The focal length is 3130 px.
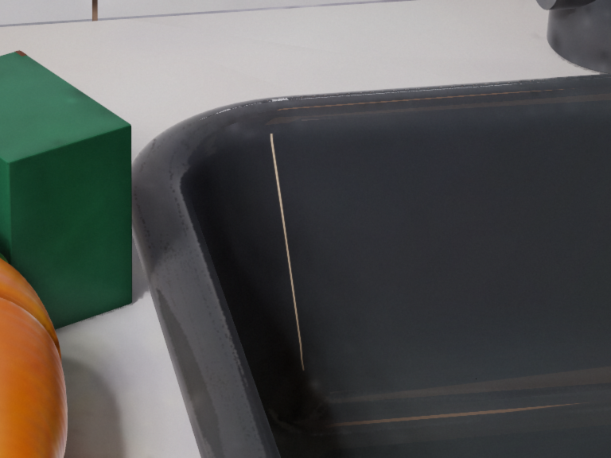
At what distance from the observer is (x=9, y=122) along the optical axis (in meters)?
0.570

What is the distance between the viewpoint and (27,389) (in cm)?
50.3

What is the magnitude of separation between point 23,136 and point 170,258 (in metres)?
0.044

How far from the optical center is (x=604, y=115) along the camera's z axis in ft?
2.177

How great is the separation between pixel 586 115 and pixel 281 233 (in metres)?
0.069

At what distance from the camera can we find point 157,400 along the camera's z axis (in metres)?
0.559

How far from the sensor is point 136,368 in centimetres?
56.8

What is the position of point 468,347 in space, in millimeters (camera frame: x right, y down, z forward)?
(35, 25, 671)

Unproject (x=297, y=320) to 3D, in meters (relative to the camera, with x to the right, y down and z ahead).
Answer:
(-0.002, 0.019, 0.661)

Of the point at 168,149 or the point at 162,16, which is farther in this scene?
the point at 162,16

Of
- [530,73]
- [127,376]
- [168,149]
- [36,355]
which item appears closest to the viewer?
[36,355]

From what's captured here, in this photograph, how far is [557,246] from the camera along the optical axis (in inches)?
26.34

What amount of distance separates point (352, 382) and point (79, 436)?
129mm

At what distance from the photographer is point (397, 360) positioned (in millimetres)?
668

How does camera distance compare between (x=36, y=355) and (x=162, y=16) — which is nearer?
(x=36, y=355)

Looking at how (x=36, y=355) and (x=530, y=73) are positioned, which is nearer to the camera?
(x=36, y=355)

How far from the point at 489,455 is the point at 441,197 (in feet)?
0.181

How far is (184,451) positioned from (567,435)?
0.142m

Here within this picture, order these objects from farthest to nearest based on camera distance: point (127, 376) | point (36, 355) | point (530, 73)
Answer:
point (530, 73), point (127, 376), point (36, 355)

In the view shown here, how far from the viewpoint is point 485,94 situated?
66.0 centimetres

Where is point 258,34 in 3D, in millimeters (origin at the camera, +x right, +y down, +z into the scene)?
(-10, -43, 693)

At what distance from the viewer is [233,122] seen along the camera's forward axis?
25.44 inches

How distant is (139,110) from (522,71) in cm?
8.5
